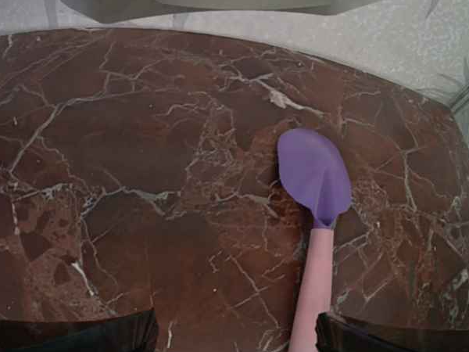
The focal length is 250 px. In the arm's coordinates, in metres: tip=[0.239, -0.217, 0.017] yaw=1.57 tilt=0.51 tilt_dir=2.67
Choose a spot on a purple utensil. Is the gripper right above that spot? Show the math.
Purple utensil: pixel (330, 182)
Going straight down, the gripper lands at: (209, 310)
Offset right in the picture ≈ 0.089 m
Offset up in the picture ≈ 0.094 m
Picture right, in the arm's axes = (cos(yaw), sin(yaw)) = (cos(1.57), sin(1.57)) = (0.001, 1.000)
Picture up, in the arm's axes = (-sin(yaw), cos(yaw)) = (-1.000, 0.001)
Move = offset right * picture right + offset up * picture up = 0.089 * (0.001, 1.000) + 0.094 * (-1.000, 0.001) = (-0.094, 0.089) m
New position = tip + move = (0.239, -0.217) + (-0.094, 0.089) = (0.145, -0.128) m
Length of the move = sqrt((-0.094)^2 + 0.089^2) = 0.129 m
Lined up (within 0.02 m)? 0.129 >= 0.02, so no
